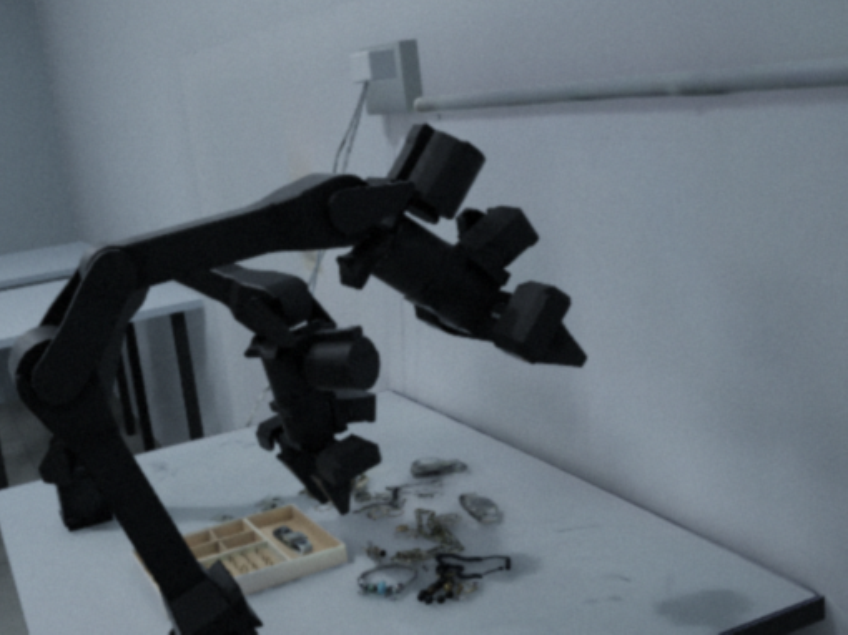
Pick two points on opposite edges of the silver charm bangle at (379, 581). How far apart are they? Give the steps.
Physical size ≈ 6.0 cm
Edges: (357, 581), (411, 581)
Size in the image = 411 − 357 = 54 px
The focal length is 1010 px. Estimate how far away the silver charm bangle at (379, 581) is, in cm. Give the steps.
Distance = focal length × physical size / size in the image = 1010 × 6.0 / 54 = 112.2 cm
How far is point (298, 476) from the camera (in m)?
1.18
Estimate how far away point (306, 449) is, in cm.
112.1
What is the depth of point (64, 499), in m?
1.38
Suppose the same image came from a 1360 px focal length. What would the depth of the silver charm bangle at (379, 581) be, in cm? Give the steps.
Distance = focal length × physical size / size in the image = 1360 × 6.0 / 54 = 151.1 cm
